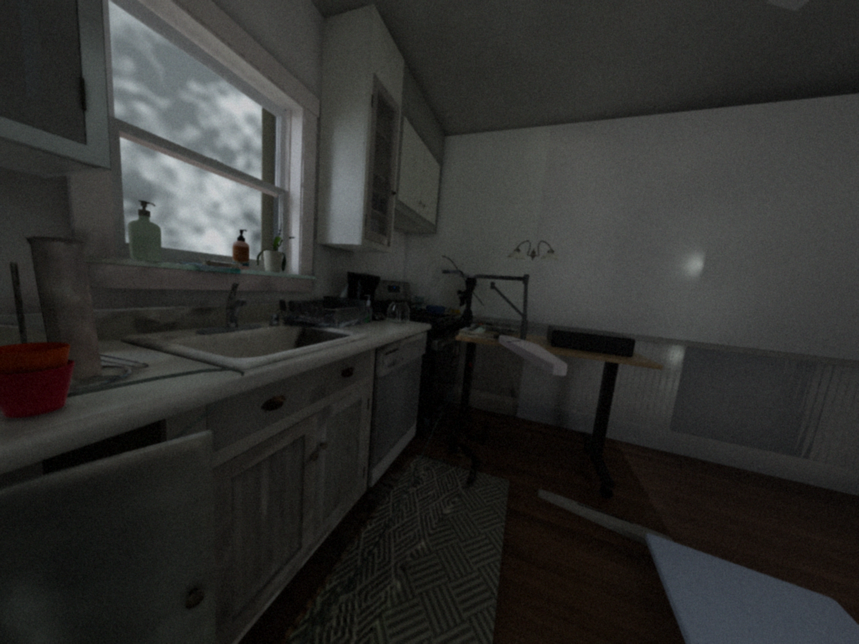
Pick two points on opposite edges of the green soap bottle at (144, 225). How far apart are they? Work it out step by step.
Physical span ≈ 20.0 cm
Edge pixels: (144, 201), (144, 260)
Span in the image = 260 − 201 = 59 px
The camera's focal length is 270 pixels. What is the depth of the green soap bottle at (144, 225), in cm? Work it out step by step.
Depth = focal length × physical span ÷ span in the image = 270 × 20.0 ÷ 59 = 91.5 cm
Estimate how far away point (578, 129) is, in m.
2.253
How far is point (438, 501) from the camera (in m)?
1.499
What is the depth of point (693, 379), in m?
2.144
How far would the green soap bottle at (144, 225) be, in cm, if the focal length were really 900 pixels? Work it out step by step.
Depth = focal length × physical span ÷ span in the image = 900 × 20.0 ÷ 59 = 305.1 cm
